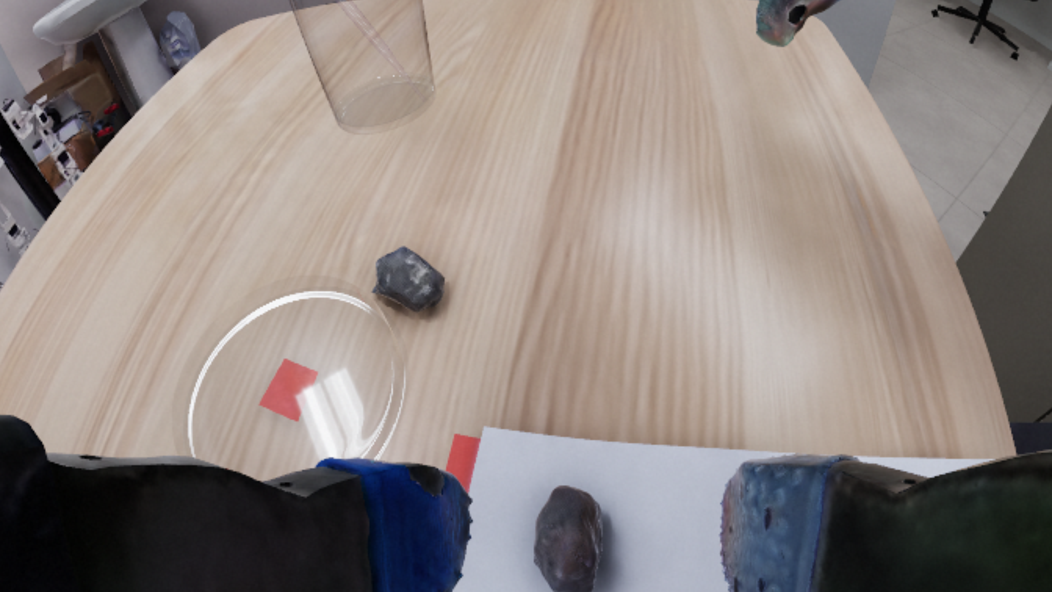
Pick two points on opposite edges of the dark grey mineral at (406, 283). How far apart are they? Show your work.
Physical size: about 1.9 cm
Edge pixels: (398, 303), (419, 256)
Apparent size = sqrt((419 - 398)^2 + (303 - 256)^2) = 51 px
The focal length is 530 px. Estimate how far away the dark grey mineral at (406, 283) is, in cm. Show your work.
Depth = focal length * physical size / apparent size = 530 * 1.9 / 51 = 19.7 cm
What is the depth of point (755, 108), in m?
0.278
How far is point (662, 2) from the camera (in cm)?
37.7
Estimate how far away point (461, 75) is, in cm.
30.4
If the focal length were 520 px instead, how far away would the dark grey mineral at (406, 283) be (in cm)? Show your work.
Depth = focal length * physical size / apparent size = 520 * 1.9 / 51 = 19.4 cm
